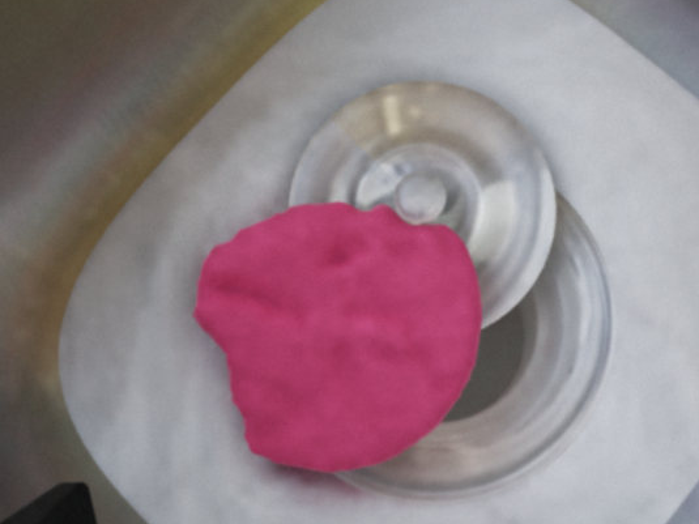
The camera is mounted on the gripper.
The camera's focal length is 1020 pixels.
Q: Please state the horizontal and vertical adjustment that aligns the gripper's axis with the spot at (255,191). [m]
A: 0.071 m to the left, 0.068 m down
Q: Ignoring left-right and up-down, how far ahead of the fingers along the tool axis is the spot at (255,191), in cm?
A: 21.3 cm
